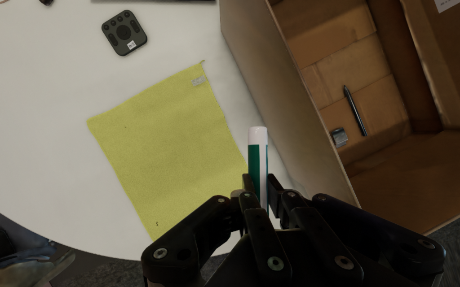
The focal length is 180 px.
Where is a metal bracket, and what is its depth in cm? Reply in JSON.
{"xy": [338, 134], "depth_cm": 46.8}
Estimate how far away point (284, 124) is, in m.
0.338
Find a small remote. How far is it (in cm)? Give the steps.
Pixel: (118, 26)
Edges: (109, 42), (139, 23)
Size in pixels = sqrt((139 - 109)^2 + (42 - 23)^2) = 36 px
Real size ≈ 8.4 cm
Distance from the camera = focal length * real size / size in pixels = 180 * 8.4 / 36 = 42.0 cm
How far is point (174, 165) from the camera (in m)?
0.476
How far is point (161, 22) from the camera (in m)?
0.447
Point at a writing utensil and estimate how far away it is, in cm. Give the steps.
Pixel: (360, 127)
Edges: (344, 85), (365, 136)
Size in pixels = sqrt((365 - 344)^2 + (136 - 85)^2) = 55 px
Real size ≈ 14.3 cm
Distance from the camera = focal length * real size / size in pixels = 180 * 14.3 / 55 = 46.8 cm
